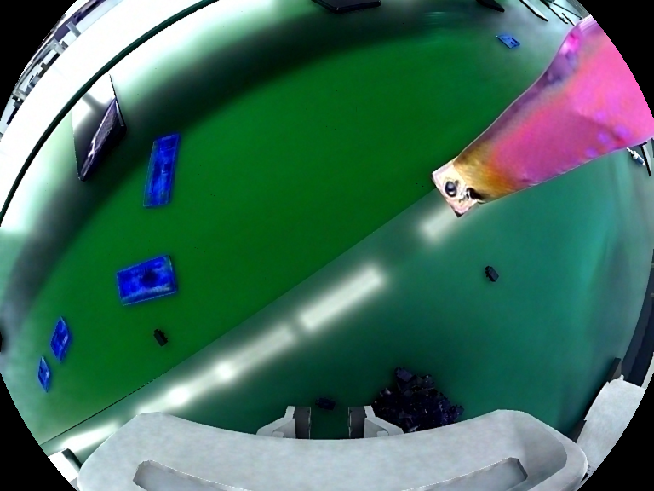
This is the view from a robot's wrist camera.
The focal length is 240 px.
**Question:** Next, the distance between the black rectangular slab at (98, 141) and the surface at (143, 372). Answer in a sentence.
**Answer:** From the black rectangular slab at (98, 141) to the surface at (143, 372) it is 24 cm.

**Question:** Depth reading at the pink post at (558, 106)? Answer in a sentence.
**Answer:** The pink post at (558, 106) is at a depth of 6 cm.

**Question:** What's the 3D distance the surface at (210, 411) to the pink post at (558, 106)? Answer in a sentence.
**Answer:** The distance separating the surface at (210, 411) and the pink post at (558, 106) is roughly 29 cm.

